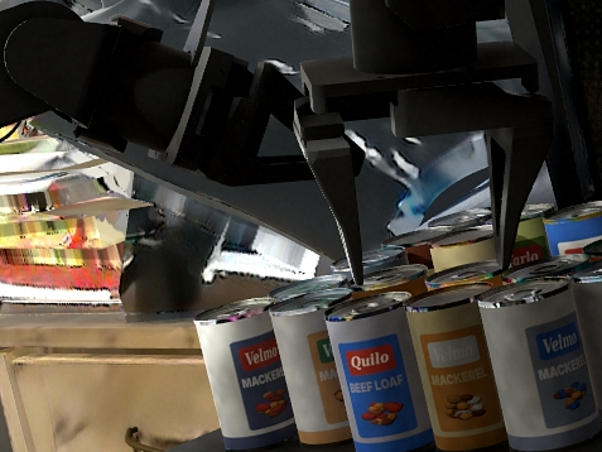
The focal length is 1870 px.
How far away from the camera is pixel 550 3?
1269 mm

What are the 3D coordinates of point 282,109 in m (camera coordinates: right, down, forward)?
(-0.011, -0.067, 1.067)

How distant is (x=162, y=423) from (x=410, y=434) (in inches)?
22.39

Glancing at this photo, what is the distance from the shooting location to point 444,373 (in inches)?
41.26

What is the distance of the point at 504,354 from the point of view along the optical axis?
101.6 cm

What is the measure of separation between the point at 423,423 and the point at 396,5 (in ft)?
1.130

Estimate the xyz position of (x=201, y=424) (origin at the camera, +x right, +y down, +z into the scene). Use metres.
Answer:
(-0.084, 0.168, 1.576)

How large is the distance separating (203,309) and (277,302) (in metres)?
0.395

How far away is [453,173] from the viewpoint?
1438mm

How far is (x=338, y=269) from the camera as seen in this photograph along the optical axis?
1.253 meters

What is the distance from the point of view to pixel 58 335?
168.6 centimetres

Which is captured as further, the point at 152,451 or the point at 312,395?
the point at 152,451

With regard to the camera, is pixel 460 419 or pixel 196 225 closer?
pixel 460 419

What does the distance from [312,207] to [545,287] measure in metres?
0.432

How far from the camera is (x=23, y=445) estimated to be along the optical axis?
5.864 ft

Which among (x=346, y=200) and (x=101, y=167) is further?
(x=101, y=167)

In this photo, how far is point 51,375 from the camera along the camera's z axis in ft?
5.664

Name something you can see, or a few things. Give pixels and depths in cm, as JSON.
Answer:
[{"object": "grey can", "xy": [537, 333], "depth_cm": 100.6}]
